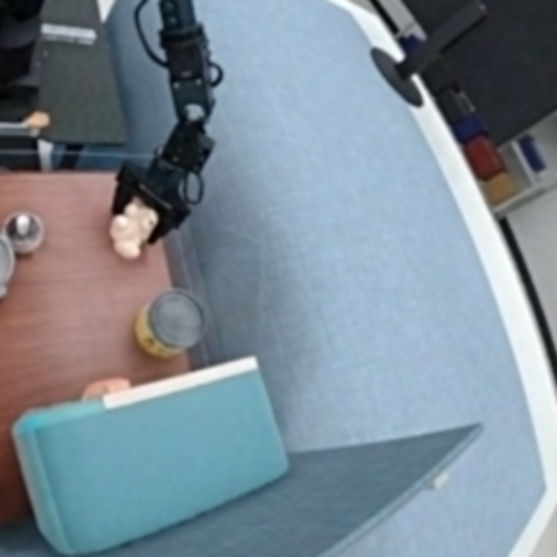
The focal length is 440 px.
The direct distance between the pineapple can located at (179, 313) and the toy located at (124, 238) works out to 0.113 meters.
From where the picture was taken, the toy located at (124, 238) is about 0.497 meters away.
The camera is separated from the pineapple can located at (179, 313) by 0.467 meters.
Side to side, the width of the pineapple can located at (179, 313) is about 0.084 meters.
